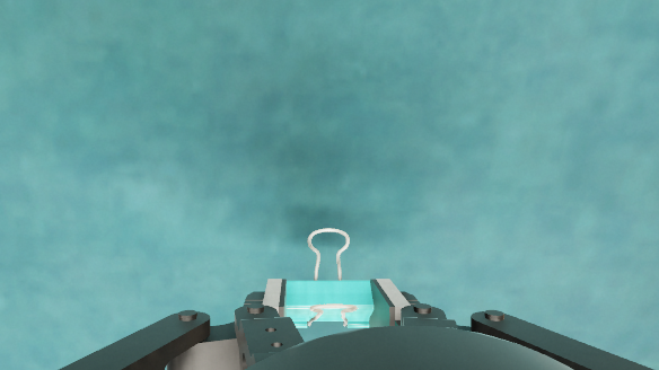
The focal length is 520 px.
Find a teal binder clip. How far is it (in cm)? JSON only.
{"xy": [323, 306], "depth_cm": 16.2}
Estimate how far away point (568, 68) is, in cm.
20.9
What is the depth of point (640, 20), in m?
0.203
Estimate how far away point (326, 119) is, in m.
0.215
